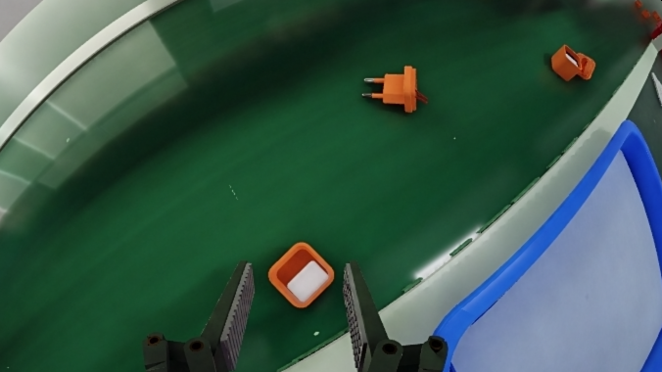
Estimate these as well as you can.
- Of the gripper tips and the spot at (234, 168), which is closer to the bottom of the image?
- the gripper tips
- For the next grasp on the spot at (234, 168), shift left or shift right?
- left
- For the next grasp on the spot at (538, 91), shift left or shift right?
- right
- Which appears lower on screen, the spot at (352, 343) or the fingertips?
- the spot at (352, 343)
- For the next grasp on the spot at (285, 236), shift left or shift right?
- left
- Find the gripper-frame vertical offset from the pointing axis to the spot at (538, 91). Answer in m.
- up: 0.152 m
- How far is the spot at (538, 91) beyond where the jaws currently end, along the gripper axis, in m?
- 0.131 m
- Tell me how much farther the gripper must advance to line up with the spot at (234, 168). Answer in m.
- 0.069 m
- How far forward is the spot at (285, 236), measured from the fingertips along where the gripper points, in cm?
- 4.0 cm
